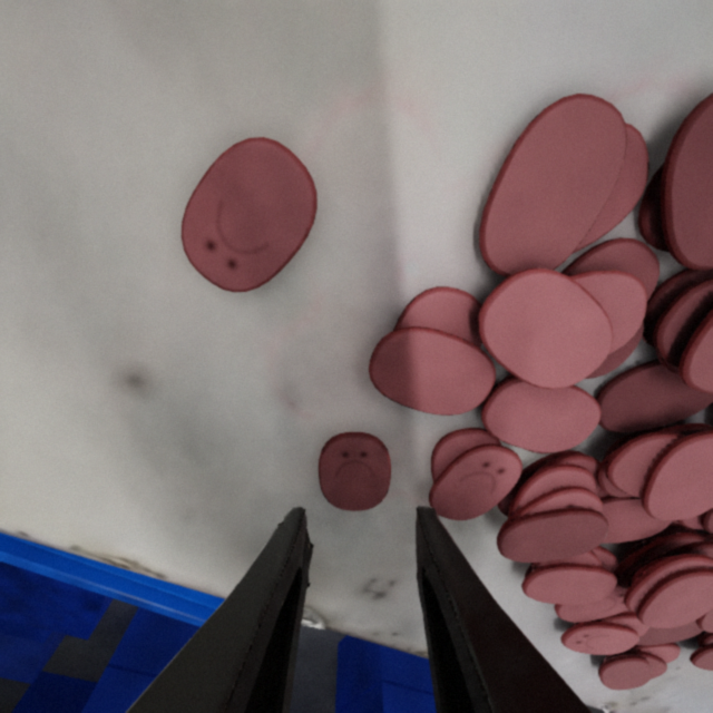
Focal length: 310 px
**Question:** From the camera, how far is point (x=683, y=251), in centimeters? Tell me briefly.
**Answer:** Measured from the camera, point (x=683, y=251) is 7 cm away.

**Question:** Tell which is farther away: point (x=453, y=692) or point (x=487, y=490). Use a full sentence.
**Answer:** Of point (x=453, y=692) and point (x=487, y=490), the camera is farther from point (x=487, y=490).

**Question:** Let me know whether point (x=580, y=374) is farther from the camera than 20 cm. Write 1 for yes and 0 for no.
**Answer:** 0

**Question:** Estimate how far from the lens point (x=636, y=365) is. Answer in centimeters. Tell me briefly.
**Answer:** The depth at point (x=636, y=365) is 9 cm.

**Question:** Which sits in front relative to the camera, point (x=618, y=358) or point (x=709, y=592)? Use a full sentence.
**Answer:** Of the two, point (x=618, y=358) and point (x=709, y=592), the one nearest the camera is point (x=618, y=358).

